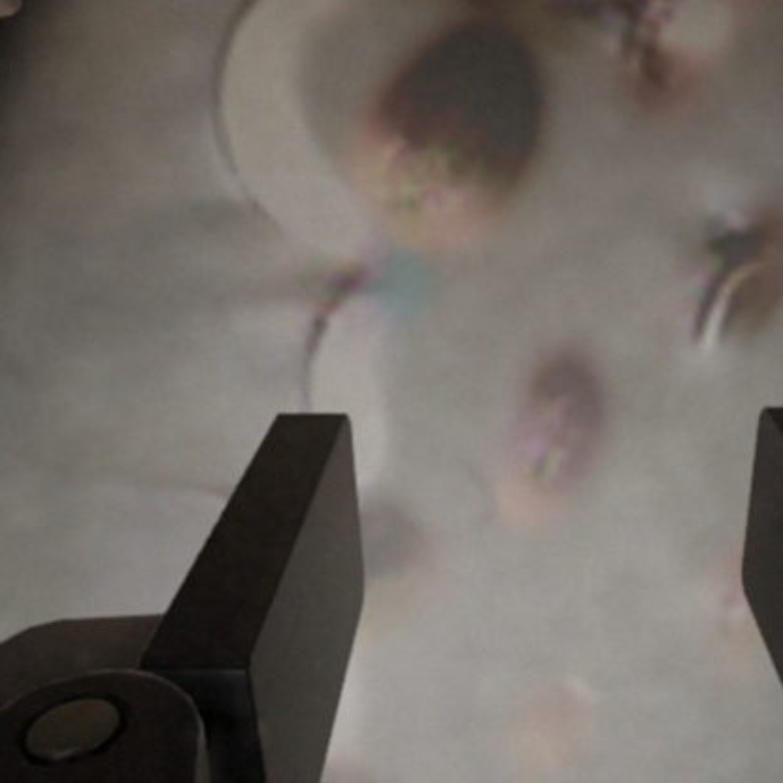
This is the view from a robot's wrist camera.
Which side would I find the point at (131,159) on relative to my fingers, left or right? left
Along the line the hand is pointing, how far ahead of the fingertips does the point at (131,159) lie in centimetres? approx. 10.1 centimeters
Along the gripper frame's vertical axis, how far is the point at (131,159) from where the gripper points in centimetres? up by 1.9 centimeters
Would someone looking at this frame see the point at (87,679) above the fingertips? no
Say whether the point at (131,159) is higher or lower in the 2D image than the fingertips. higher
